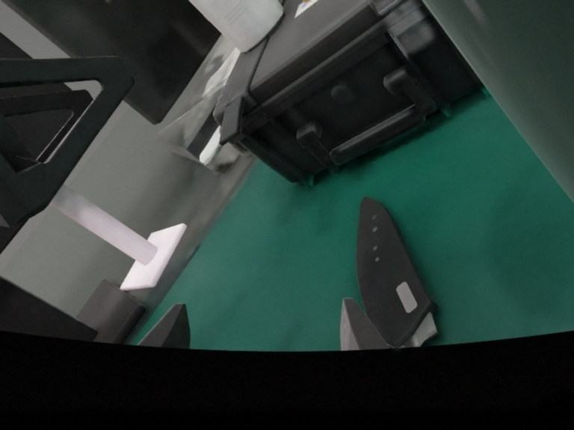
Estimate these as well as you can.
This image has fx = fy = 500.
nearer jaws the spot at pixel (84,90) vs the spot at pixel (296,89): The spot at pixel (84,90).
the knife located at (386,256) left-right offset from the gripper axis: Right 79 millimetres.
hand lateral shift for the spot at pixel (330,175): Right 51 millimetres.
gripper advance to level with the knife located at (386,256): 179 millimetres.
